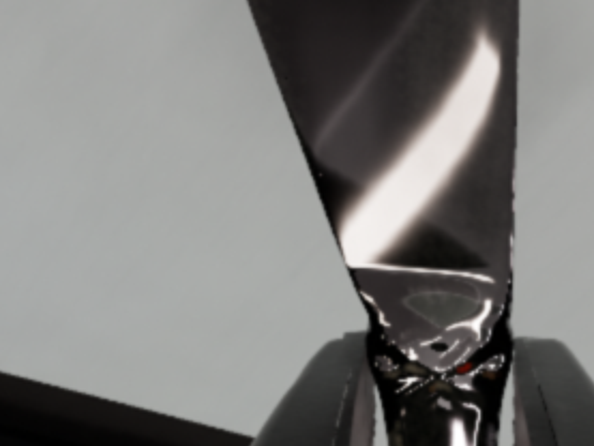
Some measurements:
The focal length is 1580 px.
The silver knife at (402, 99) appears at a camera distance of 11.7 centimetres.
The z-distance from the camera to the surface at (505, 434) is 34.2 centimetres.
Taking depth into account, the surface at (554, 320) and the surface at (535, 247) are 2.5 centimetres apart.
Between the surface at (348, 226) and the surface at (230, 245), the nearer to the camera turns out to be the surface at (348, 226).
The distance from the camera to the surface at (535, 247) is 28.7 centimetres.
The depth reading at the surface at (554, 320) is 30.6 centimetres.
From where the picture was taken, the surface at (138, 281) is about 30.1 centimetres away.
